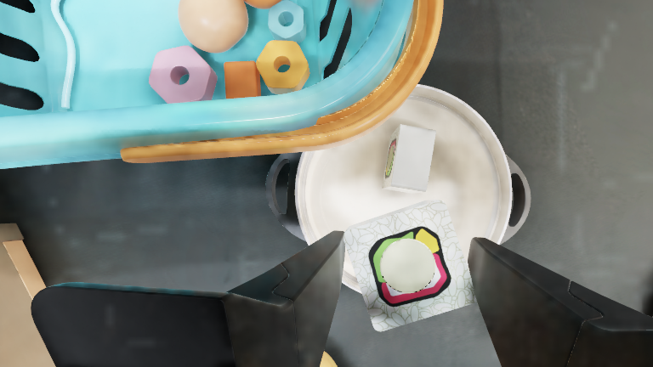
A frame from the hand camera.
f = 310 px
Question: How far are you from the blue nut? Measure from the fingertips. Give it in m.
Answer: About 0.166 metres.

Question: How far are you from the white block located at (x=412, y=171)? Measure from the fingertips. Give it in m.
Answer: About 0.081 metres.

